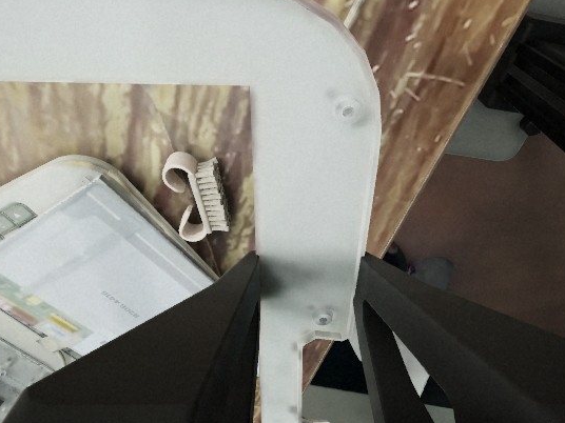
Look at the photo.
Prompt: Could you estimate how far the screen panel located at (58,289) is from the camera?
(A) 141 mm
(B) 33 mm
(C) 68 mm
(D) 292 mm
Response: D

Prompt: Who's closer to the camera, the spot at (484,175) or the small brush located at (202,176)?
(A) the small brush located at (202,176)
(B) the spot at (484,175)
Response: A

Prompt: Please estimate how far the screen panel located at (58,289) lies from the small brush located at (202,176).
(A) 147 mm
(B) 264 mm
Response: A

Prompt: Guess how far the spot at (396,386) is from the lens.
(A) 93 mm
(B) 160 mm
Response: A

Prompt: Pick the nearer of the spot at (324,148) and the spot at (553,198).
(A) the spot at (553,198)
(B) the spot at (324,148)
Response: B

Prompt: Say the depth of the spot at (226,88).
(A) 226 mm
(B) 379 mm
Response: A

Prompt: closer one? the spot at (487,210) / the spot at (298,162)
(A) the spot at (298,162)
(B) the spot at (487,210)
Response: A

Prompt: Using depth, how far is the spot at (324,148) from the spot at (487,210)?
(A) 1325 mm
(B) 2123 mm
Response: A

